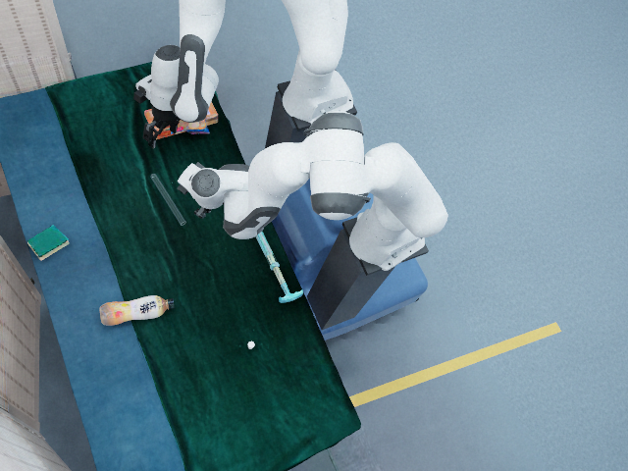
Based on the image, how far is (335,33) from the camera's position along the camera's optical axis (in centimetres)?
170.2

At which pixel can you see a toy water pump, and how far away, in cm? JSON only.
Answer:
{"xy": [270, 259], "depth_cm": 204.3}

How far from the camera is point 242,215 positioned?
5.157 feet

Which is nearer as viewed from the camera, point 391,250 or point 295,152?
point 295,152

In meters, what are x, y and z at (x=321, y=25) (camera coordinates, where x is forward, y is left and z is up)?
(1.672, -0.018, 0.529)

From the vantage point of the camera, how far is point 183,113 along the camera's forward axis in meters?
1.741

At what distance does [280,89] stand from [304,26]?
41.3 centimetres

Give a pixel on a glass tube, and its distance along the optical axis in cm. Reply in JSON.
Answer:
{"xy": [159, 183], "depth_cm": 208.9}

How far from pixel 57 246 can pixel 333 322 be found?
3.236 feet

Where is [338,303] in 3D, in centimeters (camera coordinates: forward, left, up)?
(218.4, -7.9, -22.4)

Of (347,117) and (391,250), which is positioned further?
(391,250)

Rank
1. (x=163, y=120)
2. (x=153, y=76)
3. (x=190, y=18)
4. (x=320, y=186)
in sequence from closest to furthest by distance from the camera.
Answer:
(x=320, y=186) < (x=190, y=18) < (x=153, y=76) < (x=163, y=120)

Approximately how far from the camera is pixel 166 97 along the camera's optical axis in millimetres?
1827

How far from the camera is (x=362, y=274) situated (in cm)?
192.5

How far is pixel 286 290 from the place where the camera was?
6.615ft

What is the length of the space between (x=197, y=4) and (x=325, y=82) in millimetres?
477

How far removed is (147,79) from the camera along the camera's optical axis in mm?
1883

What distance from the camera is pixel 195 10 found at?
1.575 m

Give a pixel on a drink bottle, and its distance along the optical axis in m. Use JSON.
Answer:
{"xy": [108, 311], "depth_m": 1.859}

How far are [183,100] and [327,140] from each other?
1.865 feet
